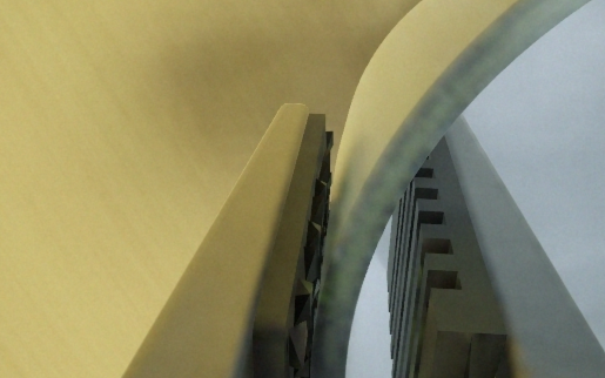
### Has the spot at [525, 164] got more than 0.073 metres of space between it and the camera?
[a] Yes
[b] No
a

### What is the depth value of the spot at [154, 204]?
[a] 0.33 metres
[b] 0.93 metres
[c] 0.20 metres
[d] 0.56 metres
c

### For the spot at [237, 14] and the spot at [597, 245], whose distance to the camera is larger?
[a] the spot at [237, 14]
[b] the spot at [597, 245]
a

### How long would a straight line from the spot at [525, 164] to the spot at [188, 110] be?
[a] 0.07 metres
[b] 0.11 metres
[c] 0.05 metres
b

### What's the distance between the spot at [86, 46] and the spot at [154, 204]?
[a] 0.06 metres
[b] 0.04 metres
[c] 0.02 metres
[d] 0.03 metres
a

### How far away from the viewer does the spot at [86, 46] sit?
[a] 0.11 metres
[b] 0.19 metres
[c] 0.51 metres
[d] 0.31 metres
b

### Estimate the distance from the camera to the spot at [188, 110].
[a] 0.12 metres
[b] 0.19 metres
b

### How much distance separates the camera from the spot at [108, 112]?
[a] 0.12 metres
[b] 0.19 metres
b

